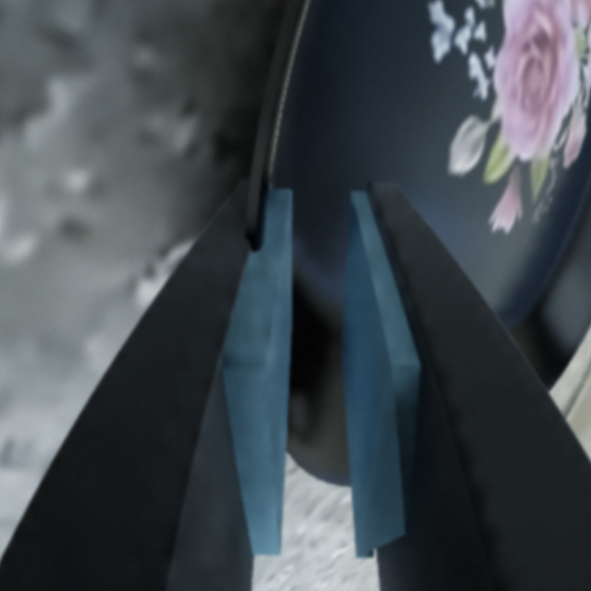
Input: Give the depth of point (501, 36) relative to the camera. [m]
Output: 0.091m.
Input: In three-dimensional space, how far apart are point (205, 33) and point (164, 411) in m?
Output: 0.054m.
Input: For this image, determine the depth of point (164, 411). [m]
Output: 0.024m.
Input: How far is point (205, 33) from where the picture was taken in m?
Output: 0.056m.
Input: Next: depth of point (551, 166) minus depth of point (258, 186). [m]
Output: 0.095m.
Input: Pick the farther one: point (325, 555) or point (338, 89).
Output: Point (325, 555).
Input: If I drew a straight line from point (501, 36) to point (325, 555), how long would it be in m?
Output: 0.187m.
